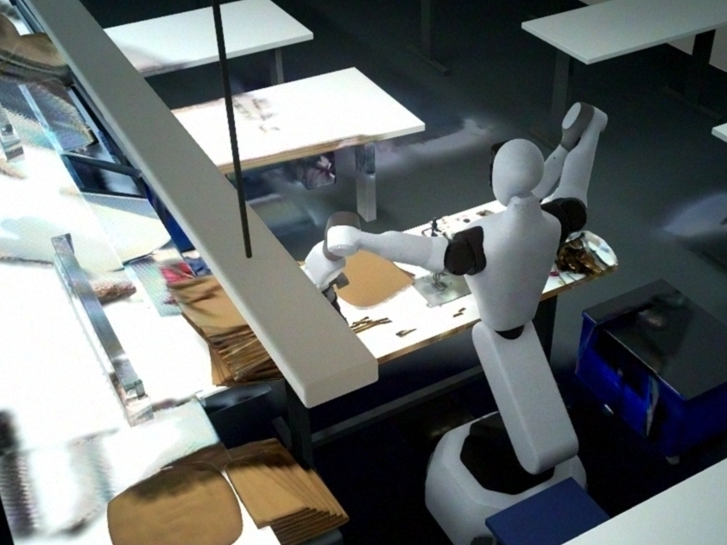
The distance from the camera to the blue container located at <597, 367> is 376 cm.
The real-world distance between the blue container located at <597, 367> and the brown rounded fabric located at <154, 526> is approximately 201 cm.
The distance between the lens and the brown rounded fabric located at <154, 526> is 247 cm.
